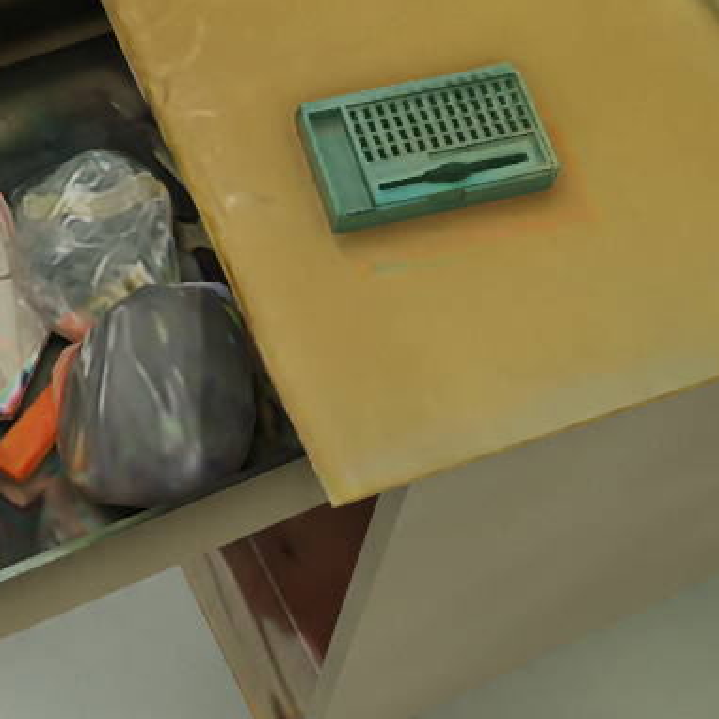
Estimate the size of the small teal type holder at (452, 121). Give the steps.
Actual size ≈ 12.2 cm
Edge pixels: (310, 171), (541, 121)
Size in the image = sqrt((541 - 310)^2 + (171 - 121)^2) = 236 px
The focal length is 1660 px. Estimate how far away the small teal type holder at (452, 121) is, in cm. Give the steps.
Distance from the camera = focal length * actual size / size in the image = 1660 * 12.2 / 236 = 85.8 cm
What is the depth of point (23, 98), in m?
1.00
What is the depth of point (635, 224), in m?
0.85
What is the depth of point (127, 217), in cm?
93.9
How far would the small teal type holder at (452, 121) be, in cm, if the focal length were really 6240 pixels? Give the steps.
Distance from the camera = focal length * actual size / size in the image = 6240 * 12.2 / 236 = 322.6 cm
